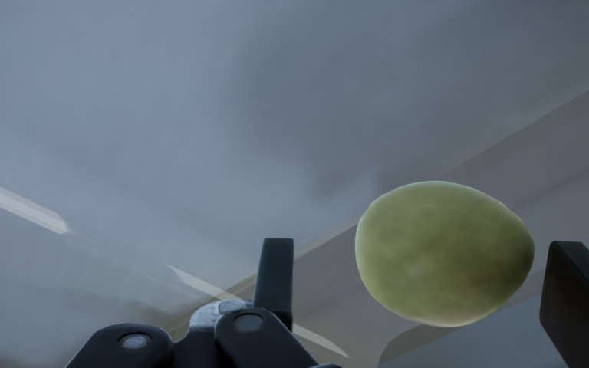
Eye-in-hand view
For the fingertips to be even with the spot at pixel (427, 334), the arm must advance 31.9 centimetres.
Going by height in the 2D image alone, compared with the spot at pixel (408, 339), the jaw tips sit higher.
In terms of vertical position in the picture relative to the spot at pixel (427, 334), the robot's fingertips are further up.
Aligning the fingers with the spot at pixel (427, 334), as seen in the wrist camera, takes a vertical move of 20.4 centimetres down.
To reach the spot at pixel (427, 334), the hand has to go right.
